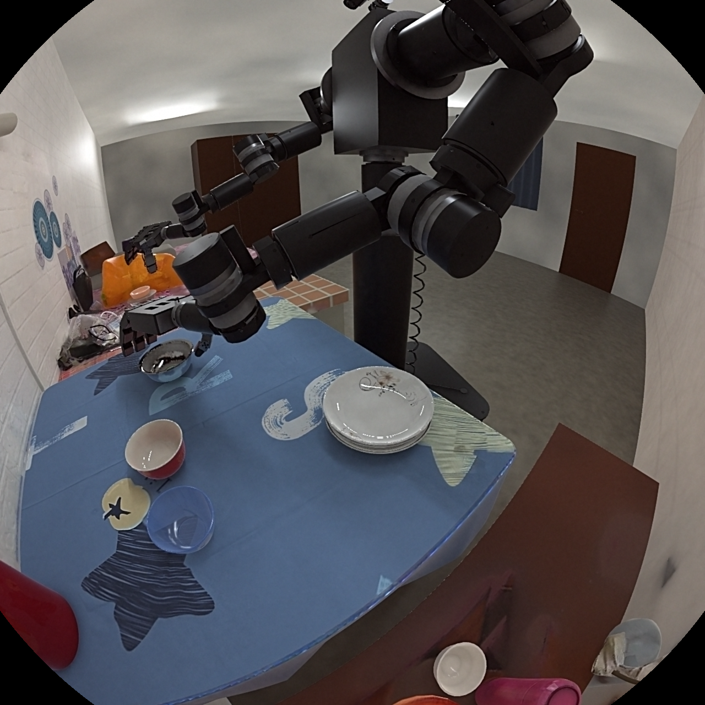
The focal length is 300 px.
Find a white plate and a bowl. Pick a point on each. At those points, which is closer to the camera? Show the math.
White plate: pixel (374, 407), depth ≈ 48.2 cm
Bowl: pixel (155, 455), depth ≈ 40.4 cm
Compare the depths: 40.4 < 48.2
Closer: bowl
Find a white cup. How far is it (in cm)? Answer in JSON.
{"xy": [453, 676], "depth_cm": 25.0}
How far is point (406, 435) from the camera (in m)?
0.415
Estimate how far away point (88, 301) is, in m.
1.205
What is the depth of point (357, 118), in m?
0.540
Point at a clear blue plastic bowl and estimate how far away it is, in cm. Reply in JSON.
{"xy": [174, 509], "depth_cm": 32.2}
